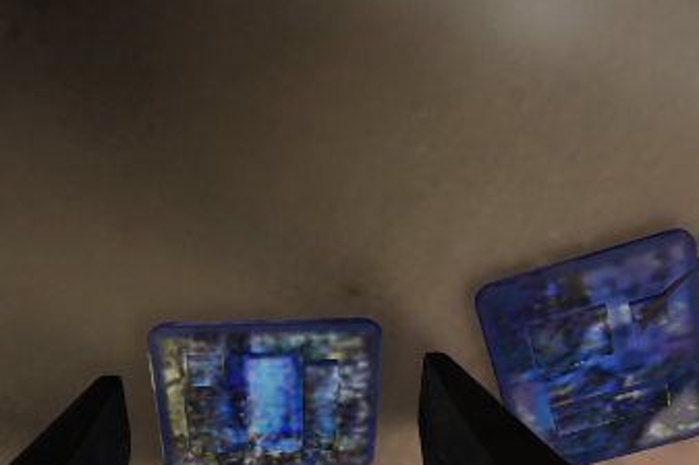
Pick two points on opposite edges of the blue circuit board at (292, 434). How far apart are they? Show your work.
True size ≈ 3.3 cm
Opposite edges: (162, 453), (377, 422)
Apparent size = sqrt((377 - 162)^2 + (453 - 422)^2) = 217 px
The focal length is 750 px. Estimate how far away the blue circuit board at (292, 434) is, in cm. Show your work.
Distance = focal length * true size / apparent size = 750 * 3.3 / 217 = 11.4 cm
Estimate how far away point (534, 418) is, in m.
0.114
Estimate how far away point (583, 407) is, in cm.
11.1
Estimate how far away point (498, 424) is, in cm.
8.4
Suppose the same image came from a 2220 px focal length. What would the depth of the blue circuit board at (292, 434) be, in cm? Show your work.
Distance = focal length * true size / apparent size = 2220 * 3.3 / 217 = 33.8 cm
